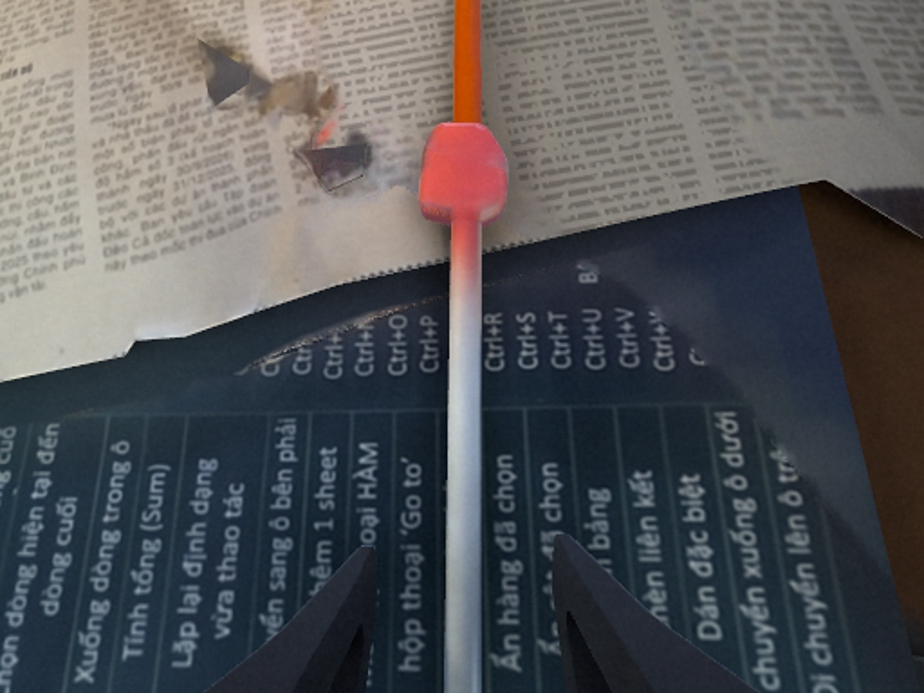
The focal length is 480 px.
The surface at (850, 13) — how far ahead of the fingertips along the approach axis?
Answer: 10.2 centimeters
The surface at (785, 468) — how far ahead of the fingertips along the approach axis?
Answer: 2.2 centimeters
The surface at (2, 491) — how far ahead of the fingertips along the approach axis?
Answer: 3.2 centimeters
Side offset from my fingertips to the surface at (785, 468)?
Answer: 8.3 centimeters to the right
Where do I need to move, side to side and up and down, to be pointing at the surface at (850, 13)?
Answer: 12.7 centimeters to the right, then 12.9 centimeters up
